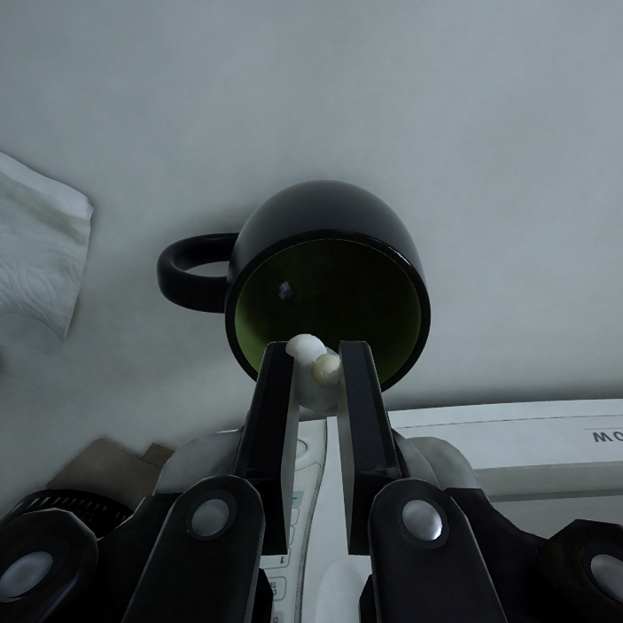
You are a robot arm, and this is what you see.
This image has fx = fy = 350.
Ranking the spot at pixel x=442, y=112 and the brown cardboard seen at x=102, y=459 by depth, the farther comes out as the brown cardboard seen at x=102, y=459.
From where the picture was taken, the black mug seen at x=324, y=280 is about 246 mm away.
In this photo, of the spot at pixel x=485, y=28 and the spot at pixel x=79, y=205, the more distant one is the spot at pixel x=79, y=205.
The extra depth of the spot at pixel x=2, y=432 over the spot at pixel x=71, y=124 is 122 mm.
